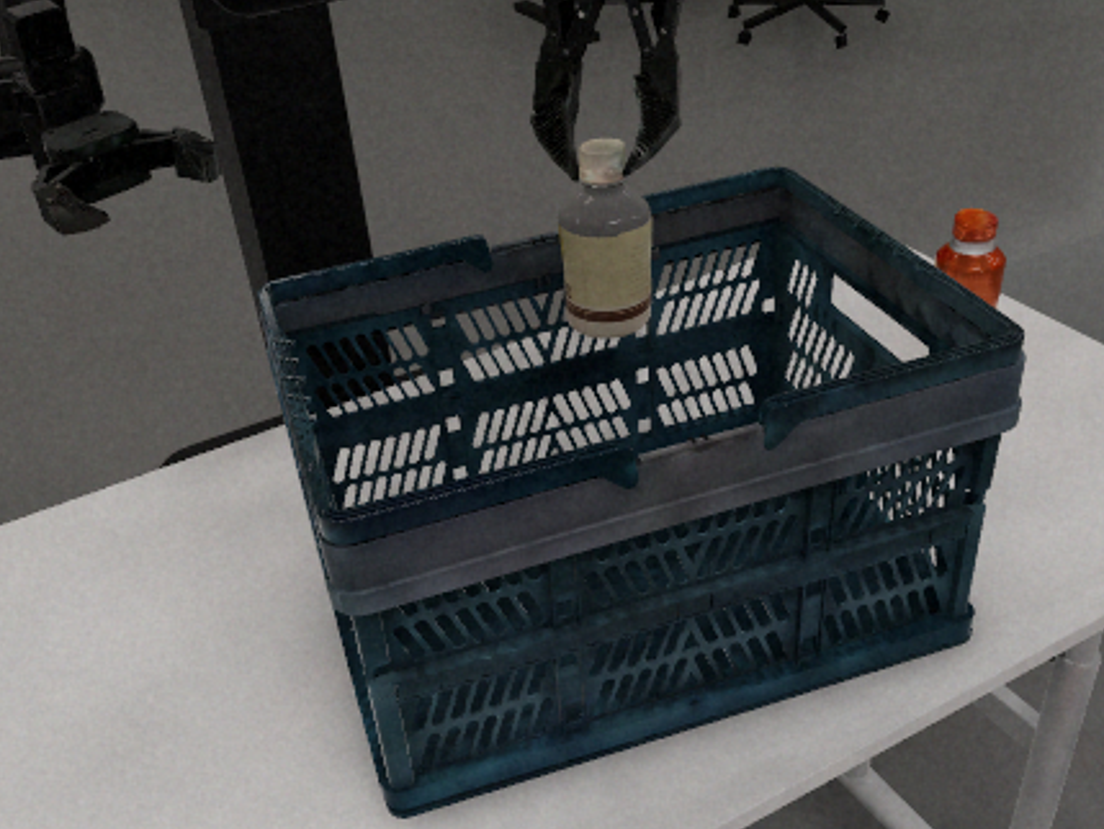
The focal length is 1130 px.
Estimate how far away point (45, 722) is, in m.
0.836
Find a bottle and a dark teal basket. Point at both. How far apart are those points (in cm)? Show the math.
Bottle: pixel (616, 297), depth ≈ 75.8 cm
Dark teal basket: pixel (544, 580), depth ≈ 67.0 cm
Gap across the image ≈ 18.6 cm
Depth gap = 75.8 − 67.0 = 8.8 cm
Total distance = √(gap across the image² + depth gap²) = √(18.6² + 8.8²) = 20.6 cm
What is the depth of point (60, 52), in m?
1.010
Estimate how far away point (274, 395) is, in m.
2.592
